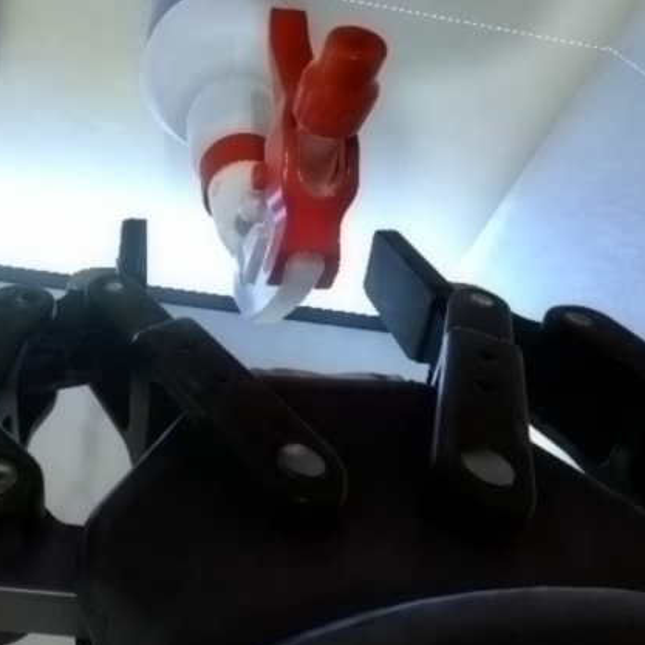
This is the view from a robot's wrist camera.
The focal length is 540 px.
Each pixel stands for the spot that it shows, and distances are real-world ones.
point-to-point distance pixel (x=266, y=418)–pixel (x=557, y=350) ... 7.7cm
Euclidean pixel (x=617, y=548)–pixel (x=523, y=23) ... 43.3cm
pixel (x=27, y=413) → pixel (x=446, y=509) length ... 7.8cm
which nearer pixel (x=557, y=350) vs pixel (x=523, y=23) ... pixel (x=557, y=350)
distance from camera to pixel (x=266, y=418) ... 8.4cm
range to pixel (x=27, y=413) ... 10.6cm
